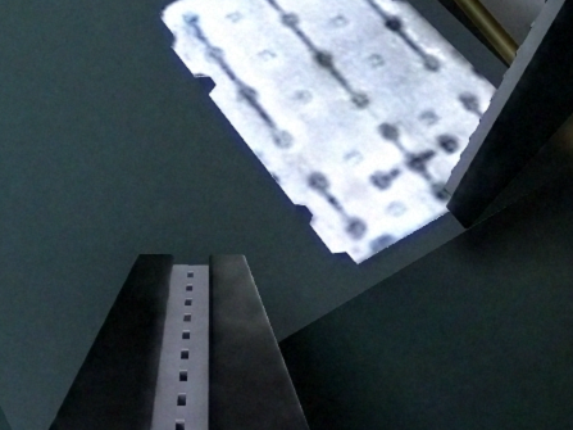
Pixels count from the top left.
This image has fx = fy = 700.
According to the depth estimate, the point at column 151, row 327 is 7 cm from the camera.
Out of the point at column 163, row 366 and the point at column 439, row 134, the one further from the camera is the point at column 439, row 134.
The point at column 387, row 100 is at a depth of 14 cm.
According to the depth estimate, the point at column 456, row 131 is 14 cm from the camera.
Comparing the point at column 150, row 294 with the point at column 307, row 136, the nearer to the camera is the point at column 150, row 294.
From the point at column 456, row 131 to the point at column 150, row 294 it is 8 cm.
